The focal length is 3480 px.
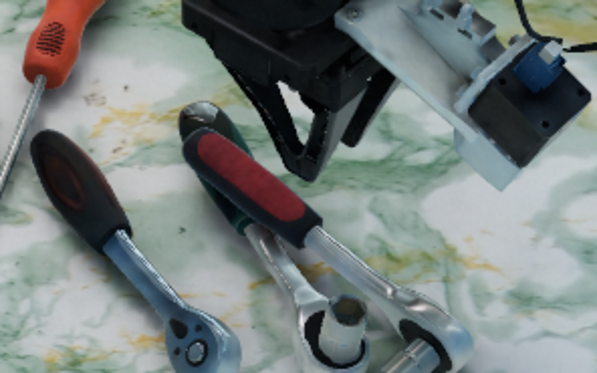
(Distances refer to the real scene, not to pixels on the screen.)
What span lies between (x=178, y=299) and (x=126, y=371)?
3.6 cm

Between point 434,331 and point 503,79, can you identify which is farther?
point 434,331

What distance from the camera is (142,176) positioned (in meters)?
1.468

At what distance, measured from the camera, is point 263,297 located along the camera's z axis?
142.9 cm

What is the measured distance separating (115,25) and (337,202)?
0.136m

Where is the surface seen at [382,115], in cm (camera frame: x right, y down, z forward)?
(3.6, -3.1, 150.3)

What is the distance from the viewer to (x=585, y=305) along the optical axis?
1.441m

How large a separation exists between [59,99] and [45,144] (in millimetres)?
44

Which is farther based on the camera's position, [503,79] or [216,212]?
[216,212]

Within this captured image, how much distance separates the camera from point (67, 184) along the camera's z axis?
1.436 m

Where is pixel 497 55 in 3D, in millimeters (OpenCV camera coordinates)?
(73, -48, 1282)

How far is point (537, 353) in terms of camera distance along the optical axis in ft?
4.665

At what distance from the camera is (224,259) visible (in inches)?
56.74

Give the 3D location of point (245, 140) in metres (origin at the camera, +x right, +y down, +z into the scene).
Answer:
(-0.023, -0.020, 1.486)

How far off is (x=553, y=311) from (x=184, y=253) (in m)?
0.155

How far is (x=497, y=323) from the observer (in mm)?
1431

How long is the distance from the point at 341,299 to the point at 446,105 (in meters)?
0.123

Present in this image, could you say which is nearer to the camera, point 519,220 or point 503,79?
point 503,79

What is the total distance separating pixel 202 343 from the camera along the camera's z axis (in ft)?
4.537

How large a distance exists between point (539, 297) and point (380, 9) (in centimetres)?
19.8

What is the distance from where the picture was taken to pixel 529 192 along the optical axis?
1481 millimetres
